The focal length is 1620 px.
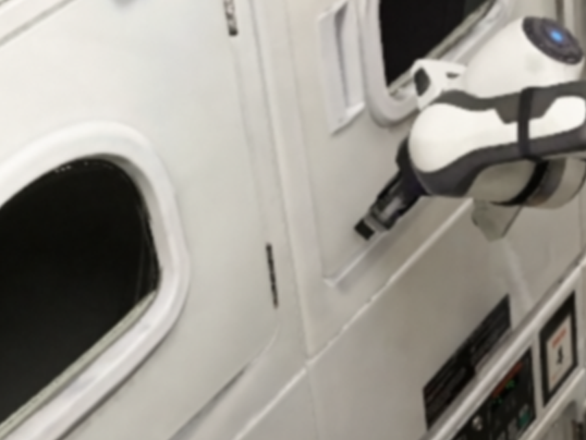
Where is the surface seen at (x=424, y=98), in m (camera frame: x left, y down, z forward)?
(-0.134, -0.124, 1.651)

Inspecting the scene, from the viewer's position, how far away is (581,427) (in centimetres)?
246.2

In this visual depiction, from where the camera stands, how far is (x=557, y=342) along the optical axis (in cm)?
234.8

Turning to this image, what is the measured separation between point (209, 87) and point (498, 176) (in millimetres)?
279

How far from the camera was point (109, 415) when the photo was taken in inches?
58.13

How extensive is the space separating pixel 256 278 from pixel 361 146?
8.83 inches

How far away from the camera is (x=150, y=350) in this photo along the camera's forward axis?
1.49m

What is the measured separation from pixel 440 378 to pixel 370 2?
55.8 cm

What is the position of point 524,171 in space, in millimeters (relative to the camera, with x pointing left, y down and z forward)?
(-213, -45, 1491)

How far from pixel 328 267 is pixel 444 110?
1.111 ft

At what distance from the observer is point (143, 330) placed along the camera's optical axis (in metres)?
1.49

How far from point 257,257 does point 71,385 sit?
27.6cm

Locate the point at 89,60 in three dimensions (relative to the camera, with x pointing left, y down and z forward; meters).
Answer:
(0.170, -0.134, 1.359)

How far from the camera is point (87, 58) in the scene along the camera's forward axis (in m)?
1.36

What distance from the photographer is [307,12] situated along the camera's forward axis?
162.6cm

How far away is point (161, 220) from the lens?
1475mm

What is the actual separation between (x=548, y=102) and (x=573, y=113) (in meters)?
0.03

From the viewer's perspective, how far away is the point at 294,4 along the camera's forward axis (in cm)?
160.4
